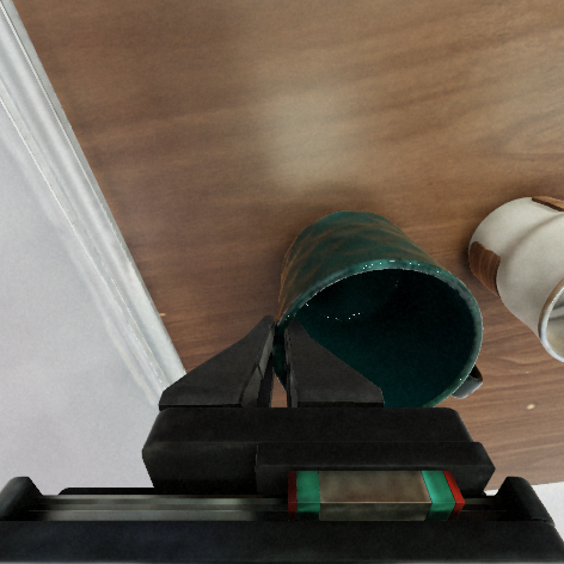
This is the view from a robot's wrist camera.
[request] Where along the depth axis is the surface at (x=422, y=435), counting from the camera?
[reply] 0.062 m
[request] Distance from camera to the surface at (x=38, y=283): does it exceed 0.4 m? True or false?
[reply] false
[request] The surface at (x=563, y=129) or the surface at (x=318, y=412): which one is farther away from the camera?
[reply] the surface at (x=563, y=129)
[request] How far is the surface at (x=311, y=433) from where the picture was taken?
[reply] 0.064 m
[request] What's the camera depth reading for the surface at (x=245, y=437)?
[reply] 0.063 m
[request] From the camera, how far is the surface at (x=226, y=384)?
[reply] 0.077 m
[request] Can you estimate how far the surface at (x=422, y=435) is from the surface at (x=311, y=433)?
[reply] 0.023 m
